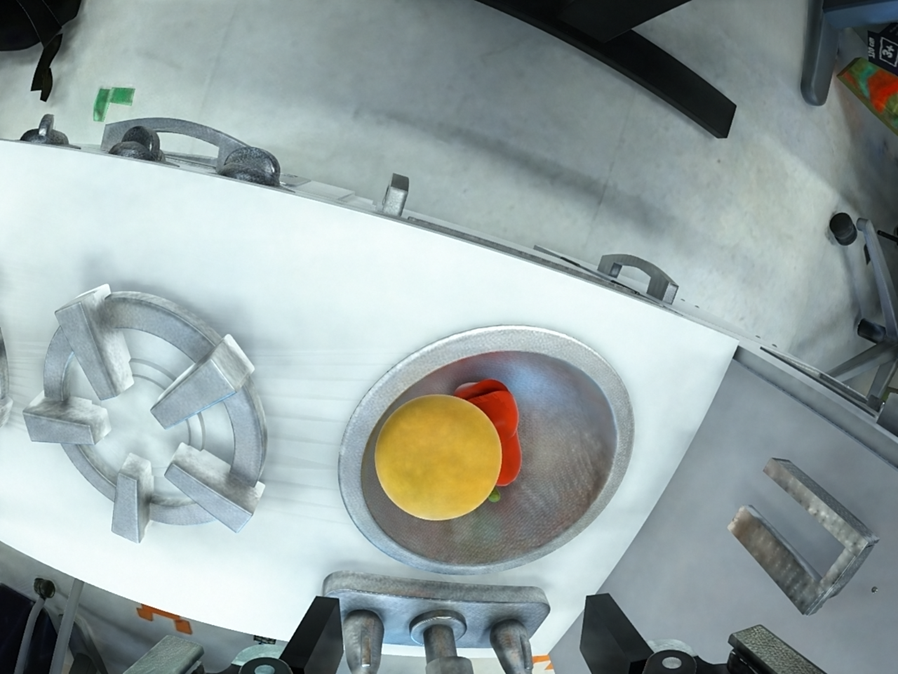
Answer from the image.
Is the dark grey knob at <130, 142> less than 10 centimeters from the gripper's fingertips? no
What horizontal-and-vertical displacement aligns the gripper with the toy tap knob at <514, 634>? right: 3.8 centimeters, down: 9.7 centimeters
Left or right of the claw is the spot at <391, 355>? left
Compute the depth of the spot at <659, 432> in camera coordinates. 24.2 centimeters
